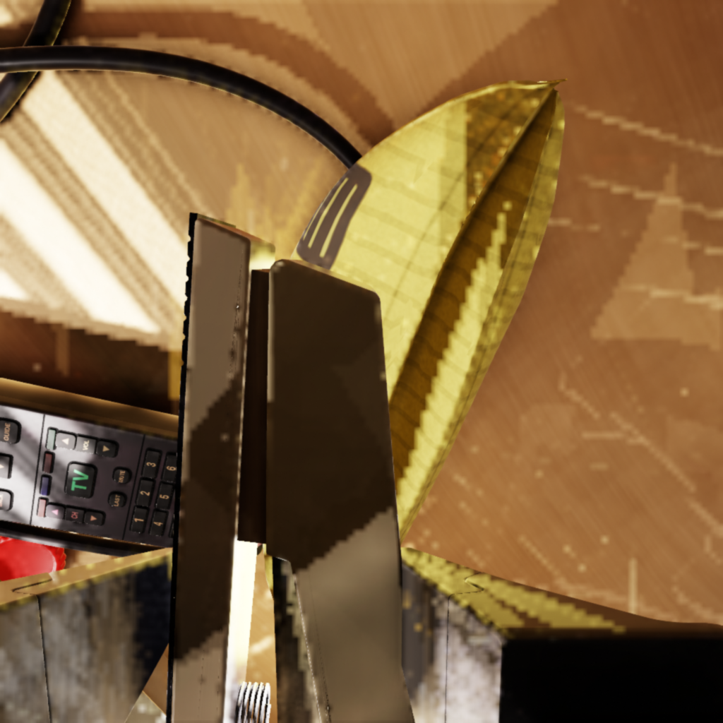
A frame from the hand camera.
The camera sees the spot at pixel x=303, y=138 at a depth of 208 mm.
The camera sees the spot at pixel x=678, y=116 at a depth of 218 mm.
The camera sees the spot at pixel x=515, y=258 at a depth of 177 mm.
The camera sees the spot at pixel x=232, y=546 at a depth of 110 mm.
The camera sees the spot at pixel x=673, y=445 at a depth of 282 mm.
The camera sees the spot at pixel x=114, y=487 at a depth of 231 mm.
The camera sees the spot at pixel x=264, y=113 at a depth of 203 mm.
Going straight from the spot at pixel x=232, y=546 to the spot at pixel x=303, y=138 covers 147 mm.
